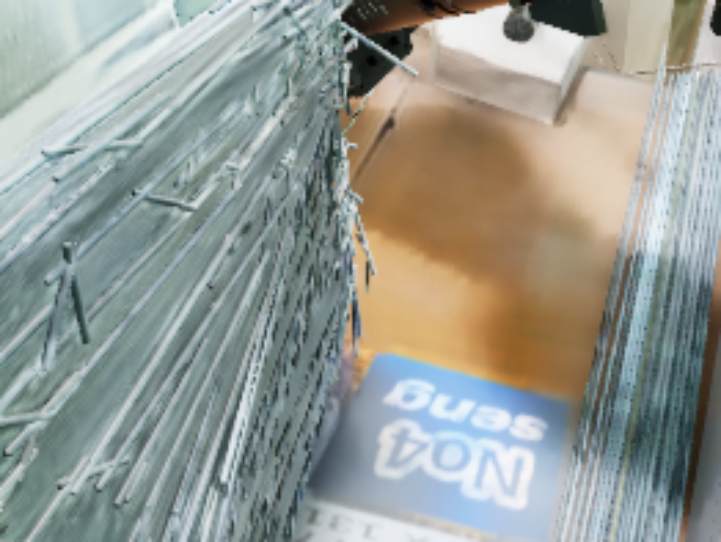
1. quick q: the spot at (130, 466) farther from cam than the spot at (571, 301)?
no
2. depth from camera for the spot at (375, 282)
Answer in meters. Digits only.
0.489
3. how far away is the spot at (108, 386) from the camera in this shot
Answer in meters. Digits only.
0.211
